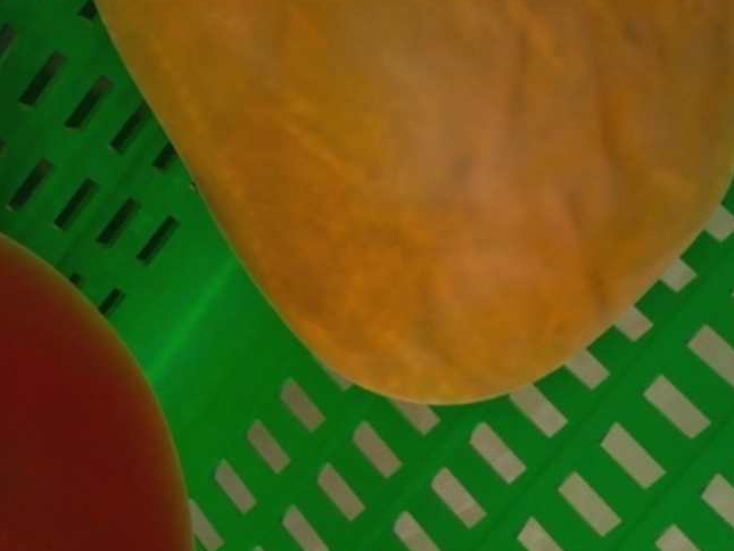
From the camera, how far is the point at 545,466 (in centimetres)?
15.9

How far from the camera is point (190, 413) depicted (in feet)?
0.61

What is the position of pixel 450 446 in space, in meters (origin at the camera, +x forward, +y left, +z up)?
(0.166, -0.010, -0.020)

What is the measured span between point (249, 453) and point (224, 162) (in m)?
0.07

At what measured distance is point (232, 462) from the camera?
0.18 m

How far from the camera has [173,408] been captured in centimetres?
18.8

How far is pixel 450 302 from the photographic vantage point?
0.12 m

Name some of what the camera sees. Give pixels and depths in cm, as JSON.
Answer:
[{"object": "green plastic basket", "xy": [208, 363], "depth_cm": 18.6}]

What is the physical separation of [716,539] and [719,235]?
0.351 feet

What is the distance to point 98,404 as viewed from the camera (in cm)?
11.9

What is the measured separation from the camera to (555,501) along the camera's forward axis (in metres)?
0.16

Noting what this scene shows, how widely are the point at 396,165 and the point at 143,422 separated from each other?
3.4 centimetres

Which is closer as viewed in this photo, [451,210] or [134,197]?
[451,210]

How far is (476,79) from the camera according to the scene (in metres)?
0.11

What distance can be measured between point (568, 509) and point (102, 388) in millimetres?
60

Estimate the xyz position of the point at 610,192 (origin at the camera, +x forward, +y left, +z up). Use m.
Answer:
(0.118, -0.020, 0.007)

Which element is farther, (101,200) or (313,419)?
(313,419)

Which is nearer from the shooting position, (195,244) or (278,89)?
(278,89)
